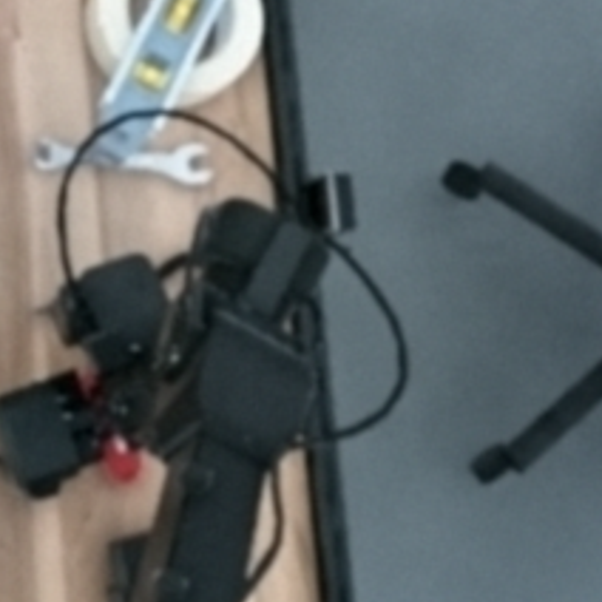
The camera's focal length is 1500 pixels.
Estimate how far from the lens pixel [396, 239] is.
Answer:
approx. 1.94 metres
Estimate how far from the lens pixel [398, 481] is.
Answer:
approx. 1.90 metres
Estimate how far from the lens pixel [231, 296] is.
Answer:
approx. 0.81 metres
